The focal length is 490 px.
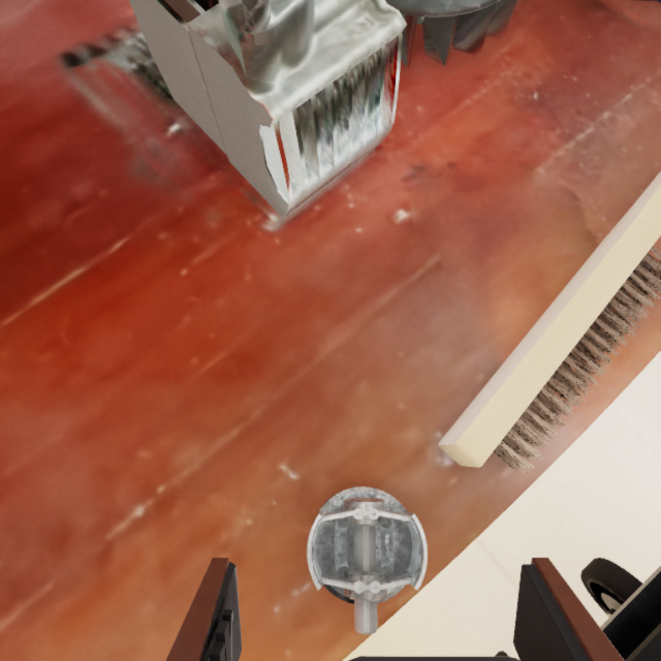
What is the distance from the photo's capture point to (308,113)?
217 mm

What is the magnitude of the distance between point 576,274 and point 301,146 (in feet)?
0.54

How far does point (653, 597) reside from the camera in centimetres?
72.9

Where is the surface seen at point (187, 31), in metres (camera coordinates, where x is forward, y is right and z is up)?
(0.206, -0.060, 0.125)

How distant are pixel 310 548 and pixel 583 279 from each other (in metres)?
0.18

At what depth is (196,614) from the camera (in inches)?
4.25

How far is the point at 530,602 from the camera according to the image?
119 millimetres

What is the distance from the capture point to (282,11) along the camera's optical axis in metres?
0.18

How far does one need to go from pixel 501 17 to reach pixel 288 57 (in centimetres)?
19.4

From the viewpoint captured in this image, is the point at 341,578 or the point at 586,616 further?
the point at 341,578

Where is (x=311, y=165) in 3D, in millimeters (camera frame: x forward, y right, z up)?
(254, -10, 85)

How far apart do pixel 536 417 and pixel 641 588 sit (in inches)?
28.21

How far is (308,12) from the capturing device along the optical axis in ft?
0.63

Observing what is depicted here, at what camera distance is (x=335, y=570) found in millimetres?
220

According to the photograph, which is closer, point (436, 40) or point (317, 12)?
point (317, 12)

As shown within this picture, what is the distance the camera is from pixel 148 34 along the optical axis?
0.25 m

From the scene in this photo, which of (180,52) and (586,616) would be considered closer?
(586,616)
